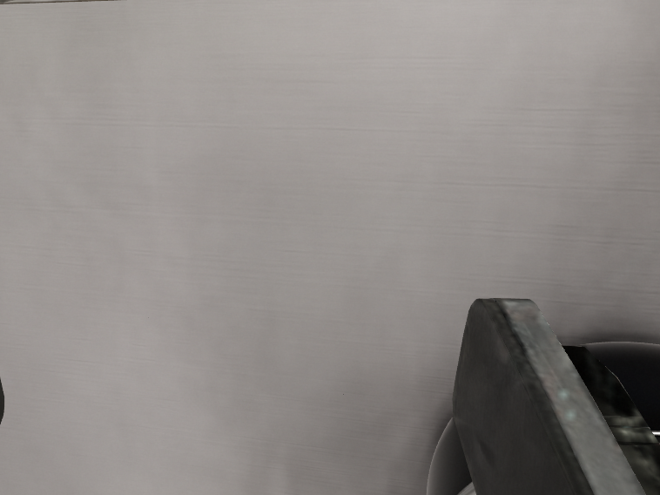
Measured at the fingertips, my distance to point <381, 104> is 32 centimeters.
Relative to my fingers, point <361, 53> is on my right.
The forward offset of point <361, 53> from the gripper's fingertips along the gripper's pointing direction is 31 centimeters.
